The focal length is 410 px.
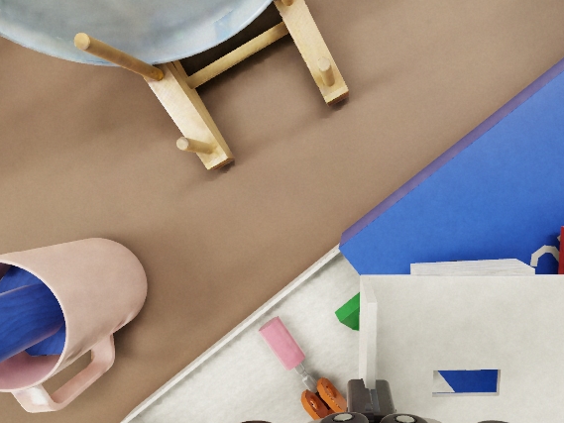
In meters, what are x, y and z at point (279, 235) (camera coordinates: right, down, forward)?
(0.000, 0.020, 0.333)

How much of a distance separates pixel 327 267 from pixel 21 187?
0.253m

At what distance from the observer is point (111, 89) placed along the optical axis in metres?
0.347

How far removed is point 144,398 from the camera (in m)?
0.366

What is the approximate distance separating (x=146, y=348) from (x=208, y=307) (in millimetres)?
64

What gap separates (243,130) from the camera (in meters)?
0.331

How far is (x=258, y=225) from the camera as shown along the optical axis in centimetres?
33.5

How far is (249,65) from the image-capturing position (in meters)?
0.326

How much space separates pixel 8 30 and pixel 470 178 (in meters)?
0.263

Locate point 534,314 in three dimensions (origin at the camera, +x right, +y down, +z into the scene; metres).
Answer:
(0.094, 0.038, 0.136)

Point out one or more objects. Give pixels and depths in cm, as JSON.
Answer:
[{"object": "pink mug", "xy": [92, 275], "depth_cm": 29.4}, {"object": "wooden plate rack", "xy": [166, 77], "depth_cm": 30.0}, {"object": "pink cylinder", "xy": [275, 330], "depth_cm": 31.5}]

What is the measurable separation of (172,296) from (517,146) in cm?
28.4

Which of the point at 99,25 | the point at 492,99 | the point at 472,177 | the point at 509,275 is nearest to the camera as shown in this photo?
the point at 509,275

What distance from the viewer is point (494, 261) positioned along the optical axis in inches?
8.52

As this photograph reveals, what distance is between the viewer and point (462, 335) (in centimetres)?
14.0

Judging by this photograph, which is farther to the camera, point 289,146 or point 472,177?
point 289,146

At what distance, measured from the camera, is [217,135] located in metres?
0.321
